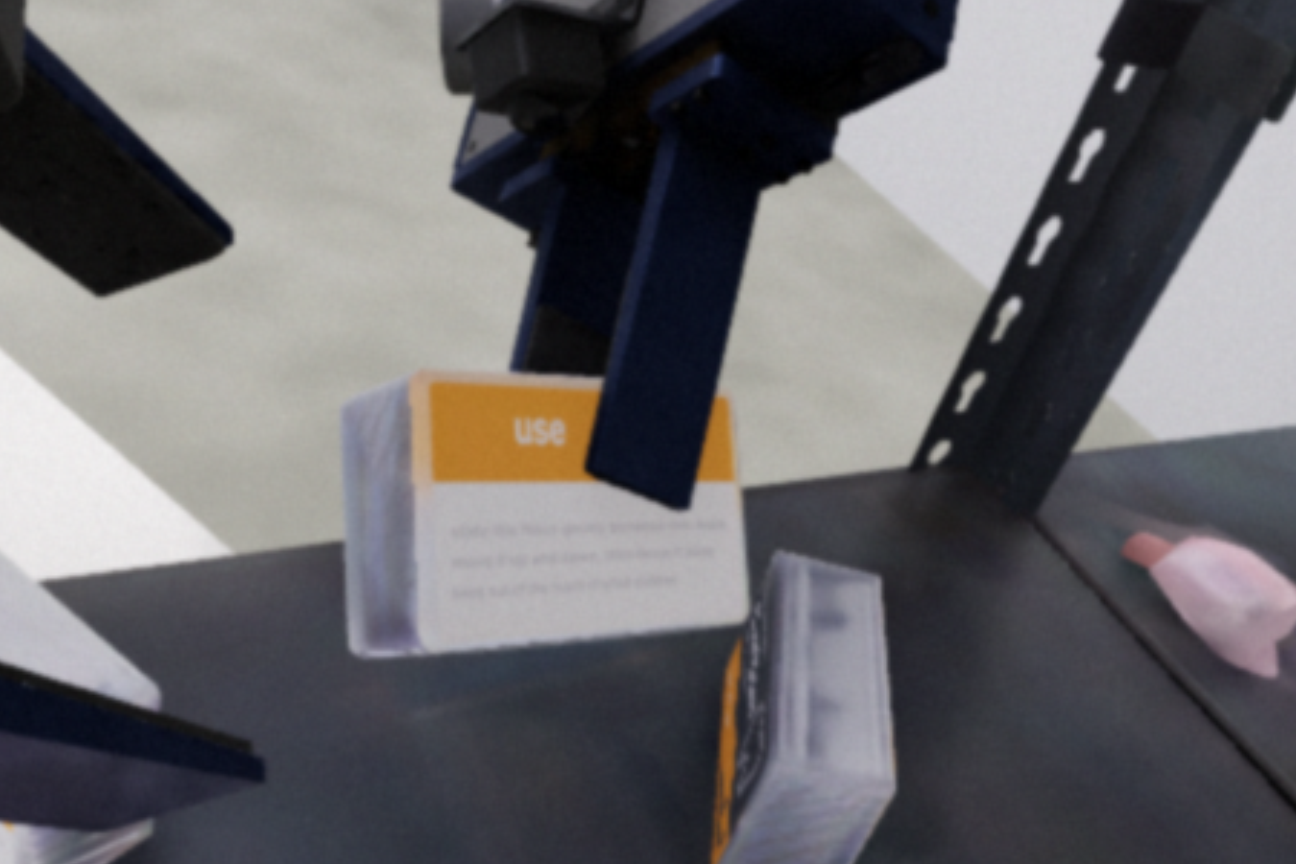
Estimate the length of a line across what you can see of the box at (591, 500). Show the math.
True span ≈ 9.0 cm
Edges: (342, 517), (740, 491)
Span in pixels = √((740 - 342)² + (517 - 491)²) = 399 px
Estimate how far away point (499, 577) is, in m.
0.253
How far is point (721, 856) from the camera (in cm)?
34.8
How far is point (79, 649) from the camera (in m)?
0.285
